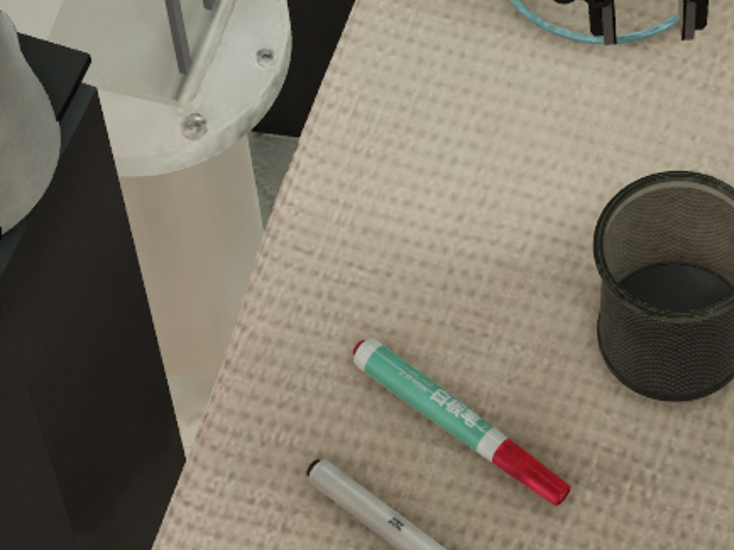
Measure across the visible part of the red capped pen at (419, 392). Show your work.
Physical size: about 9.8 cm
Endpoints: (355, 345), (497, 448)
Size in the image = sqrt((497 - 355)^2 + (448 - 345)^2) = 175 px
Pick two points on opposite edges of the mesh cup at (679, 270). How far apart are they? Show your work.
Physical size: about 12.9 cm
Endpoints: (679, 171), (679, 402)
Size in the image = 402 - 171 = 231 px
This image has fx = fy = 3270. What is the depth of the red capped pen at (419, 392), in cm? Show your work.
Depth = focal length * physical size / size in the image = 3270 * 9.8 / 175 = 183.1 cm
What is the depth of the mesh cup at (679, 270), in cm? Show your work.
Depth = focal length * physical size / size in the image = 3270 * 12.9 / 231 = 182.6 cm
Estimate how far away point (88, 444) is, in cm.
206.0
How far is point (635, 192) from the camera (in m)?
1.720
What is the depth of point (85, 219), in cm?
192.5
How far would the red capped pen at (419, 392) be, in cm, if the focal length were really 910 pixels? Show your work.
Depth = focal length * physical size / size in the image = 910 * 9.8 / 175 = 51.0 cm
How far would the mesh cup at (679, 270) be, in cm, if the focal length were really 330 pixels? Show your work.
Depth = focal length * physical size / size in the image = 330 * 12.9 / 231 = 18.4 cm
